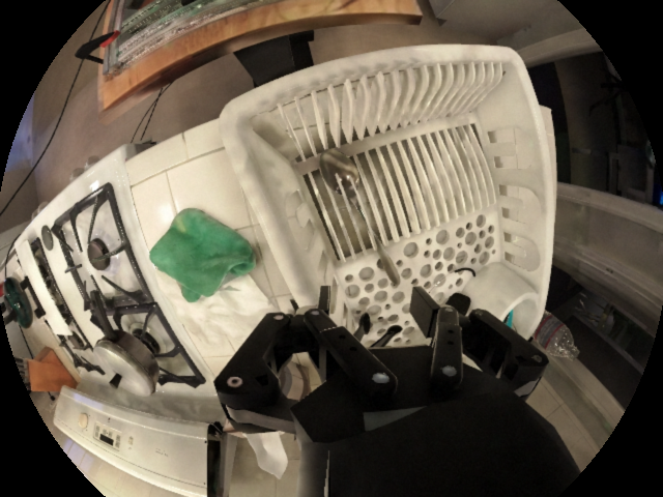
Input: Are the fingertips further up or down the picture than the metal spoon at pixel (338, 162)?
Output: The fingertips are further down in the picture.
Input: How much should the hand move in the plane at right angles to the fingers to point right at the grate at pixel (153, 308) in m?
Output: Correction is 0.355 m left and 0.111 m down.
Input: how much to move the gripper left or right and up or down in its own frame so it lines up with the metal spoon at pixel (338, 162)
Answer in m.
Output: The sideways and vertical offset from the gripper's axis to the metal spoon at pixel (338, 162) is 0.022 m left and 0.109 m up.
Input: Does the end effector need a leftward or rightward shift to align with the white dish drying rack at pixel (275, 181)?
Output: Left, I think.
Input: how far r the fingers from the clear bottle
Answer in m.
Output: Distance is 0.415 m.
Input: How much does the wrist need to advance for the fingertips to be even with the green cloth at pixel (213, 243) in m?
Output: 0.130 m from the fingertips.
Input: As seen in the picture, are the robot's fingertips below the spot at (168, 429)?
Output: No.
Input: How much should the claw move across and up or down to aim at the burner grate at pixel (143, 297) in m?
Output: 0.369 m left and 0.088 m down should do it.
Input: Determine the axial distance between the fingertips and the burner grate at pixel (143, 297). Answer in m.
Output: 0.127 m forward.
